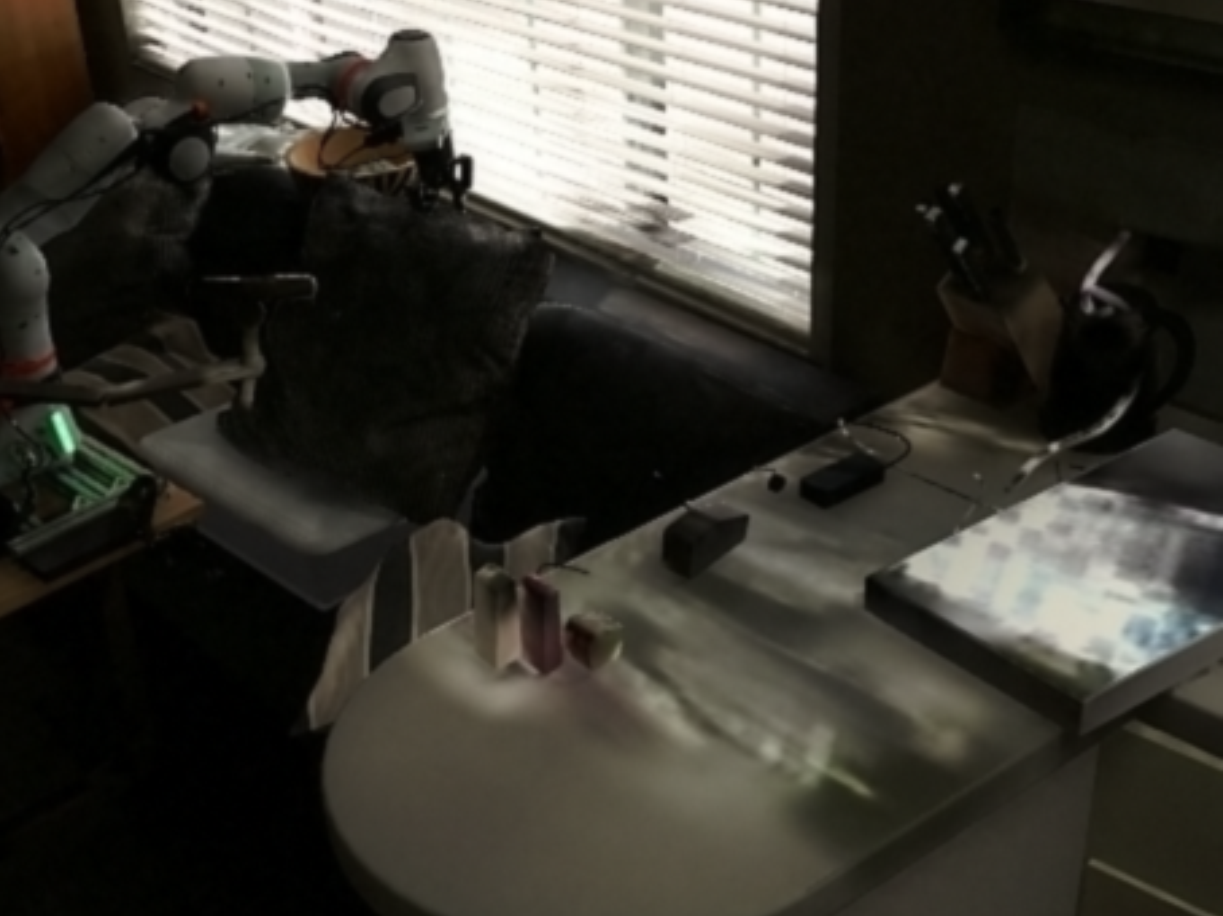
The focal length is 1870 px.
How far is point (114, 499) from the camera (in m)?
3.006
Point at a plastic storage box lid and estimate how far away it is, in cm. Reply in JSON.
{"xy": [197, 453], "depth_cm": 345.8}
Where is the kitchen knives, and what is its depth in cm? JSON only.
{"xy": [971, 224], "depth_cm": 249.5}
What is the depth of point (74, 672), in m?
3.967
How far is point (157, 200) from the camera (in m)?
3.979
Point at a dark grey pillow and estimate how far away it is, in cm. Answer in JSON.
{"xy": [432, 394], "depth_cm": 318.8}
